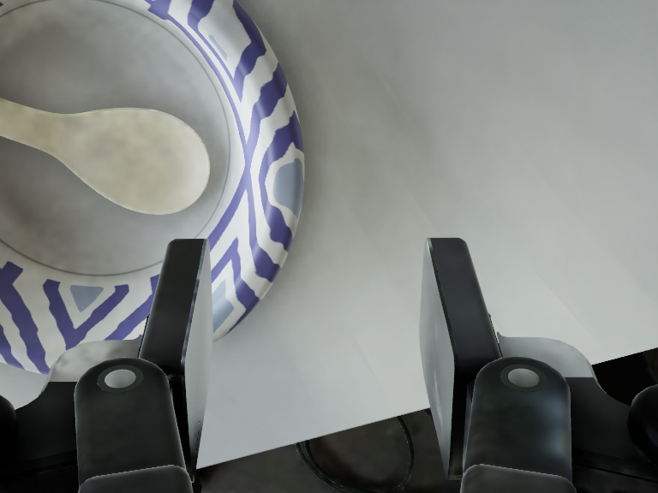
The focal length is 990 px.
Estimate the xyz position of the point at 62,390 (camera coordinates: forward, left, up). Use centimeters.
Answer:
(13.1, 3.5, -1.9)

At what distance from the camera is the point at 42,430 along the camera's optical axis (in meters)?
0.12

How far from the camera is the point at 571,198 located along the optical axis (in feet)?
1.12

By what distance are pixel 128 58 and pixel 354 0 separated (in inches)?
3.04

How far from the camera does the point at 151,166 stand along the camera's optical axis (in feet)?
1.11

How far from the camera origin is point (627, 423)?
0.406 ft

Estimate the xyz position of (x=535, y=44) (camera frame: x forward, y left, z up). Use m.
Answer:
(0.323, -0.067, 0.065)

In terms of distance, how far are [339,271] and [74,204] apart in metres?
0.10

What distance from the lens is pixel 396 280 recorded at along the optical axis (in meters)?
0.35

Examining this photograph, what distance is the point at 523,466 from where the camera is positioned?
4.36 inches

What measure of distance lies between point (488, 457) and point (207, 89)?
238 millimetres

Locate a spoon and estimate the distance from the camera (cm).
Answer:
[104,145], 33.0 cm

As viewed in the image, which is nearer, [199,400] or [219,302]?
[199,400]

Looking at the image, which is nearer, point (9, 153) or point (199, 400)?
point (199, 400)

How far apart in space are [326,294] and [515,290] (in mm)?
67

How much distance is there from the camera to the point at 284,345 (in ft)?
1.20

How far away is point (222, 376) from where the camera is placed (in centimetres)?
37.2

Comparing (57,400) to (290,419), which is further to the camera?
(290,419)
